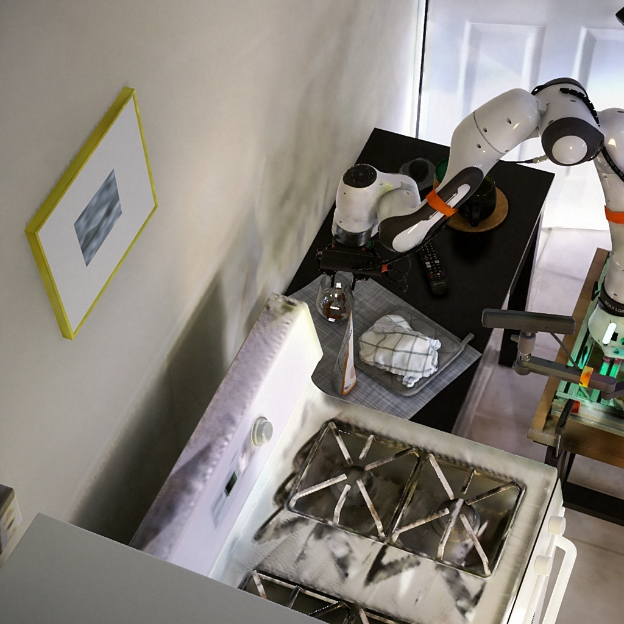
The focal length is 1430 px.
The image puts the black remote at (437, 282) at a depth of 3.44 m.
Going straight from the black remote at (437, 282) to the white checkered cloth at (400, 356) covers 0.29 m.
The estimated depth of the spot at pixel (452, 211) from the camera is 2.94 m.
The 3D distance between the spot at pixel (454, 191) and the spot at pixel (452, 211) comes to 0.05 m.
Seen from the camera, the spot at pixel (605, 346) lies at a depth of 3.26 m.
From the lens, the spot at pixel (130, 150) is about 2.29 m away.
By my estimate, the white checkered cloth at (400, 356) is 3.24 m from the camera.
